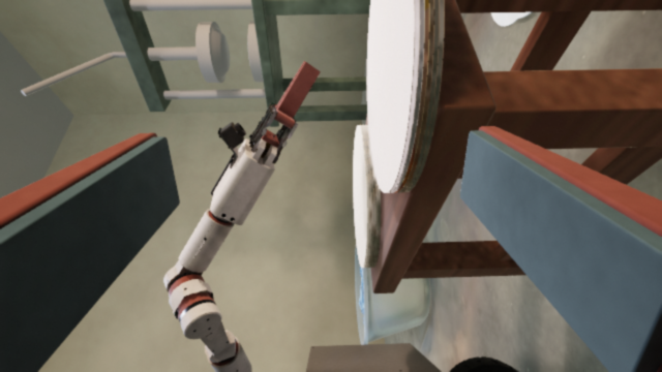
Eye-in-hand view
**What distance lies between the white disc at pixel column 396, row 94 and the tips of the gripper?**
approximately 5.6 inches

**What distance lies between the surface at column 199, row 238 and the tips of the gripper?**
approximately 15.2 inches

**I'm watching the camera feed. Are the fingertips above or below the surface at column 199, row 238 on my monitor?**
above

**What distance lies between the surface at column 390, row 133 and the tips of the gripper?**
approximately 6.3 inches

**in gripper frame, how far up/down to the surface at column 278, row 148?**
3.6 inches down

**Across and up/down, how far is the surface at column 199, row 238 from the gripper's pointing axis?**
6.2 inches left / 8.1 inches down

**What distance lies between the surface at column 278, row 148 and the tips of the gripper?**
approximately 12.8 inches

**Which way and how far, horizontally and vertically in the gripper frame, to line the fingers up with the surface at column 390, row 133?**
2.0 inches right / 1.3 inches down

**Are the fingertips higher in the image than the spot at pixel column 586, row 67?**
no

